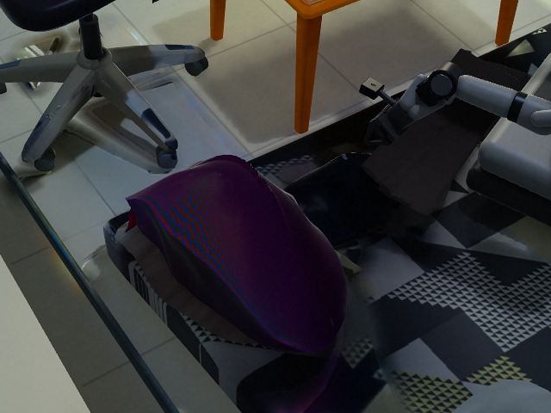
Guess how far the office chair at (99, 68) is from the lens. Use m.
2.64 meters.
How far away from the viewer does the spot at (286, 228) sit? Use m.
2.13 meters.
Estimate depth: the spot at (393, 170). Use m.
2.44 meters.
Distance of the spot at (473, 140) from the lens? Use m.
2.59 meters.
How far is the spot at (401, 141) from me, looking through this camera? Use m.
2.53 meters.
